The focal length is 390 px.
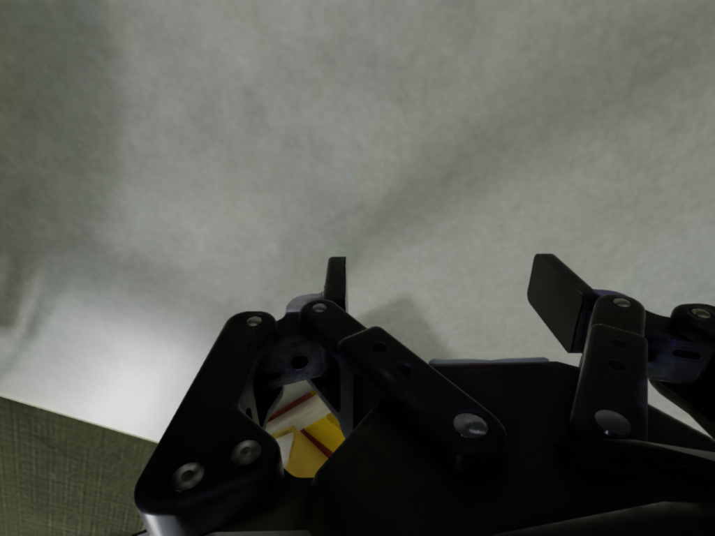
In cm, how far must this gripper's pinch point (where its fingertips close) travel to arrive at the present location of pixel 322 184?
11.6

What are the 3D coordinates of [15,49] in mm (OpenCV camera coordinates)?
(-195, -124, 224)

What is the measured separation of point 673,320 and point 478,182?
0.156 m

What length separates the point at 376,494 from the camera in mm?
66

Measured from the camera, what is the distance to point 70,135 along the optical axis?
24.6 cm

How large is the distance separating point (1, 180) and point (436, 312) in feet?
1.034

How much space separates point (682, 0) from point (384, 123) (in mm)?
162

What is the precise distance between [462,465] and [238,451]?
0.039 metres

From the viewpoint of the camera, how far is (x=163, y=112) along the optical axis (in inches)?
9.34

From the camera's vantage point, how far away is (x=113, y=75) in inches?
8.99

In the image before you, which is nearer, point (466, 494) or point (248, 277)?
point (466, 494)

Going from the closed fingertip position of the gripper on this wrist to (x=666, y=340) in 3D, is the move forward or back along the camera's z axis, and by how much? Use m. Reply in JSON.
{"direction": "back", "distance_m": 0.060}

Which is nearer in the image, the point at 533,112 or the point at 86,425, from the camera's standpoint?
the point at 533,112

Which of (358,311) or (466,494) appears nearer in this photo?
(466,494)

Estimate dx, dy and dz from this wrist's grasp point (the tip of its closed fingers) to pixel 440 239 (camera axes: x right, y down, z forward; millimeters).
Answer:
(24, -19, 102)

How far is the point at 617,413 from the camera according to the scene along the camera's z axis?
0.072 metres

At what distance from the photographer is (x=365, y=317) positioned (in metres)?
0.306

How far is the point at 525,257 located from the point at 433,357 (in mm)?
109

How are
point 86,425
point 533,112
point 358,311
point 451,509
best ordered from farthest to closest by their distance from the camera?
1. point 86,425
2. point 358,311
3. point 533,112
4. point 451,509

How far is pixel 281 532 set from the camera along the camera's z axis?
6.7 cm

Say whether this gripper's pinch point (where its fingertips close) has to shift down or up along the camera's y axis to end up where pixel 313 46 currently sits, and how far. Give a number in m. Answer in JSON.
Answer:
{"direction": "up", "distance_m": 0.122}

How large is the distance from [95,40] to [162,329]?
0.204m

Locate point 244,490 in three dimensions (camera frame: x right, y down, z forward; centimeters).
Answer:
(-1.9, 3.8, 6.7)

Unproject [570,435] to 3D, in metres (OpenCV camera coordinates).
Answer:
(0.040, 0.031, 0.073)

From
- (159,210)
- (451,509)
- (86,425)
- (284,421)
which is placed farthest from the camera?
(86,425)

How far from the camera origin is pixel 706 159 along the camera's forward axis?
0.781 feet

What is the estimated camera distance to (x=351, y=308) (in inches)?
11.88
